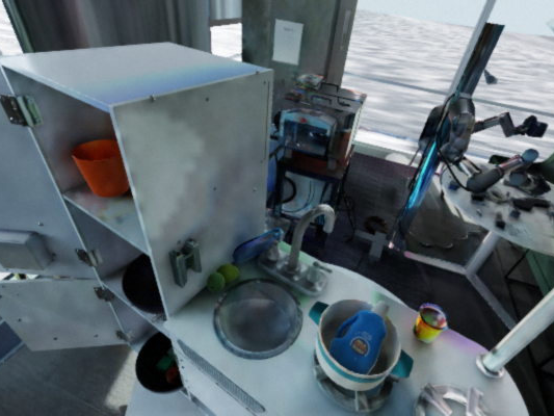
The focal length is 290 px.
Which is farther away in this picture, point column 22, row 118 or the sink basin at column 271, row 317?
sink basin at column 271, row 317
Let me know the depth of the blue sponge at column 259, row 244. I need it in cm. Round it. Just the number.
61
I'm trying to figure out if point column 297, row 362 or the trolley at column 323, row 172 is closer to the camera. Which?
point column 297, row 362
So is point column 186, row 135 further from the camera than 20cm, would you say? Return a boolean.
true
